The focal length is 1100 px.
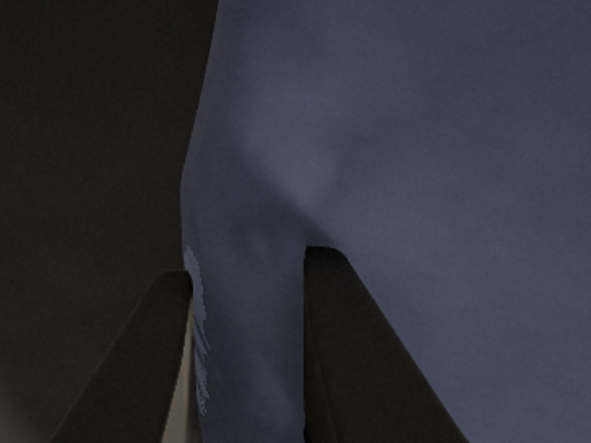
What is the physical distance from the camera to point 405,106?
82 millimetres

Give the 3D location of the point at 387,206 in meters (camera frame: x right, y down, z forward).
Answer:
(0.007, -0.001, 0.088)

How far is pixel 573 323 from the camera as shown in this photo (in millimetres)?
93

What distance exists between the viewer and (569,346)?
0.310 ft

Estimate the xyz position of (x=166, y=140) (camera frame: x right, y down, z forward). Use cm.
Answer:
(-2.3, -1.5, 19.6)

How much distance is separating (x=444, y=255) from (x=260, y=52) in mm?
23

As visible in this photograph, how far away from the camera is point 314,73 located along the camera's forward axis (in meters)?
0.08

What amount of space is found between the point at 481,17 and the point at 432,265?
0.94 inches

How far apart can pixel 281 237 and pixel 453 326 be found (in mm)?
18

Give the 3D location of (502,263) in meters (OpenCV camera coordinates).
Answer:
(0.017, 0.003, 0.090)

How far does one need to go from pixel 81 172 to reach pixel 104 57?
0.089ft

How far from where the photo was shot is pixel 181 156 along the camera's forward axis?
201 millimetres

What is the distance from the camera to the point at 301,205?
3.51 inches

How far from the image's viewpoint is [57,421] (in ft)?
0.92

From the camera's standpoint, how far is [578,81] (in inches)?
2.99

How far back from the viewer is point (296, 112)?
0.08 meters
